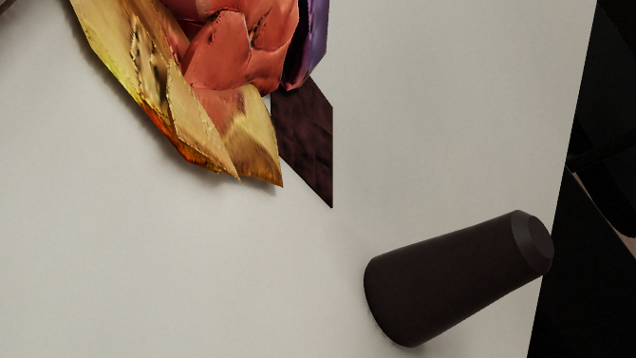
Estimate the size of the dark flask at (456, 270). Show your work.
True size ~ 17.1 cm
Edge pixels: (372, 313), (545, 226)
Apparent size = sqrt((545 - 372)**2 + (313 - 226)**2) = 194 px
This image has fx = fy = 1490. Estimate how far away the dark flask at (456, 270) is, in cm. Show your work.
Depth = focal length * true size / apparent size = 1490 * 17.1 / 194 = 131.3 cm
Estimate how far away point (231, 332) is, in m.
1.170
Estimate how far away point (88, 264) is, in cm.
107.9
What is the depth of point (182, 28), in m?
1.316
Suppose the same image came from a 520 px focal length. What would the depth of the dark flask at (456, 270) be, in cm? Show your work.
Depth = focal length * true size / apparent size = 520 * 17.1 / 194 = 45.8 cm
